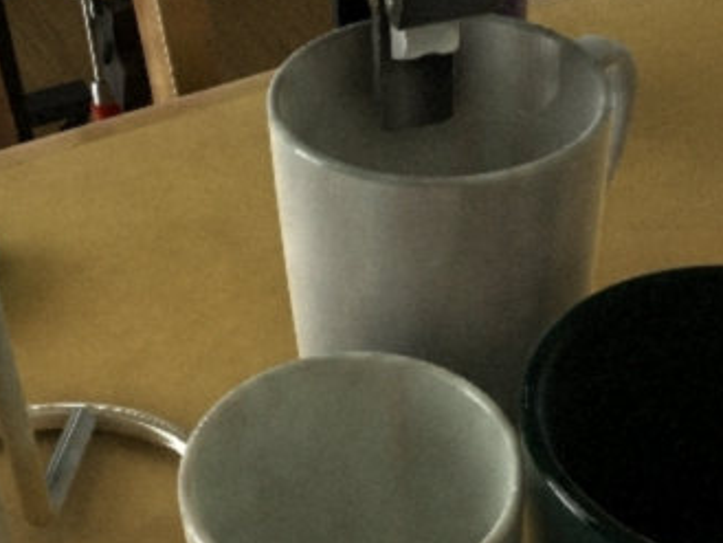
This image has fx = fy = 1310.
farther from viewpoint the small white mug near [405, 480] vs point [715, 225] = point [715, 225]
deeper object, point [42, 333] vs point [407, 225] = point [42, 333]
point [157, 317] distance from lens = 46 centimetres
